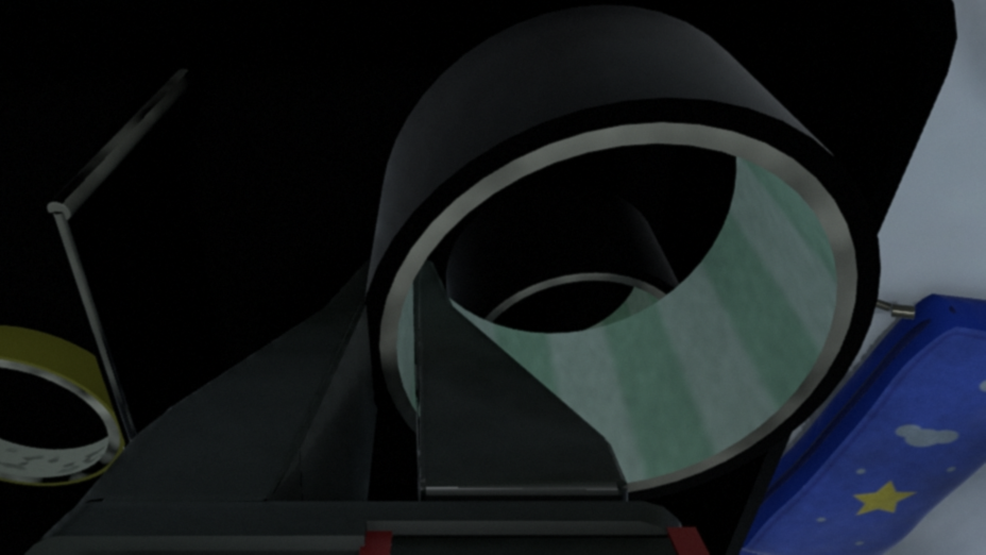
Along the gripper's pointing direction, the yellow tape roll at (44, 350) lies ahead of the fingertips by 12.2 centimetres.
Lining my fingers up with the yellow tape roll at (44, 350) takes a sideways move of 15.4 centimetres to the left.
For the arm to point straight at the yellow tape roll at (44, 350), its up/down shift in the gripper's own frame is 6.4 centimetres down.
